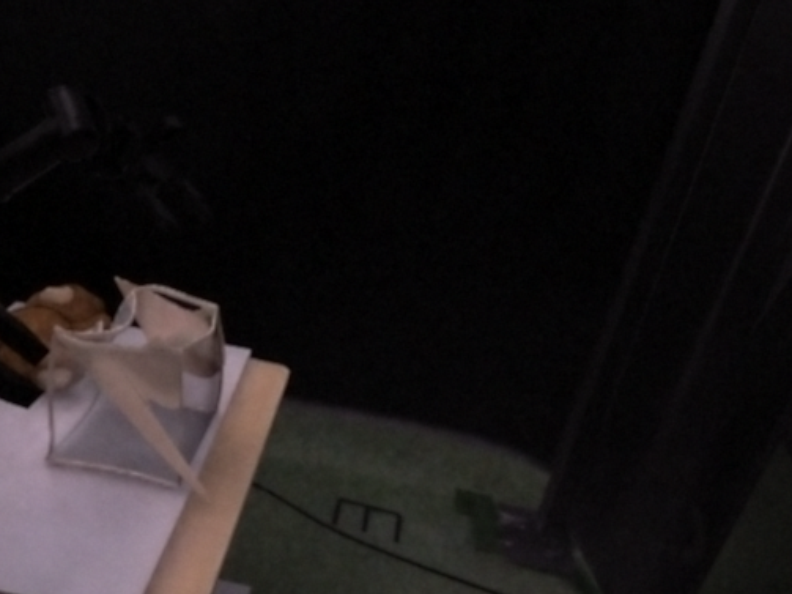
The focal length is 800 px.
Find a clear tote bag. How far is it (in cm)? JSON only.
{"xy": [134, 386], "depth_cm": 116.0}
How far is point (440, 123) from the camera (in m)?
2.05
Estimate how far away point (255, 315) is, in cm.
234.2
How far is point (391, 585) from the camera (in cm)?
204.6
